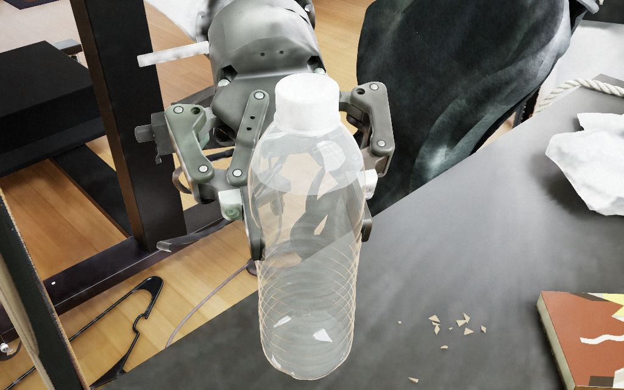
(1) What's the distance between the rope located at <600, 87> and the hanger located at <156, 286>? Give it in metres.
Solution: 0.864
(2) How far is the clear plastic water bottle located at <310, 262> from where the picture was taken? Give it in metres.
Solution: 0.279
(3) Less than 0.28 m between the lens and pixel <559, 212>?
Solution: No.
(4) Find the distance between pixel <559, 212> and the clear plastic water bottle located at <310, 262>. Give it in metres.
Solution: 0.389
